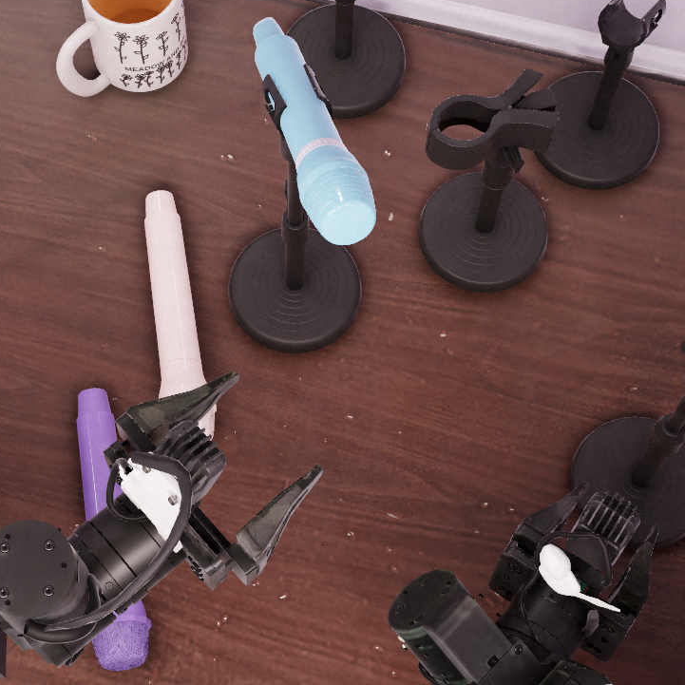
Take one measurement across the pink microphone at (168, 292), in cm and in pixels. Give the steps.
Actual span ≈ 3.3 cm
Endpoints: (152, 294), (190, 291)
Span in pixels = sqrt((190 - 152)^2 + (294 - 291)^2) = 38 px
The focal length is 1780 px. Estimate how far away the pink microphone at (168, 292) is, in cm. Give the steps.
Distance = focal length * actual span / span in pixels = 1780 * 3.3 / 38 = 154.6 cm
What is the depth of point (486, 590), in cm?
143.2
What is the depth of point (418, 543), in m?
1.449
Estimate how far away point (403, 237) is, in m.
1.553
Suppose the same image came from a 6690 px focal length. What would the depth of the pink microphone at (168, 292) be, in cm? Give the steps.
Distance = focal length * actual span / span in pixels = 6690 * 3.3 / 38 = 581.0 cm
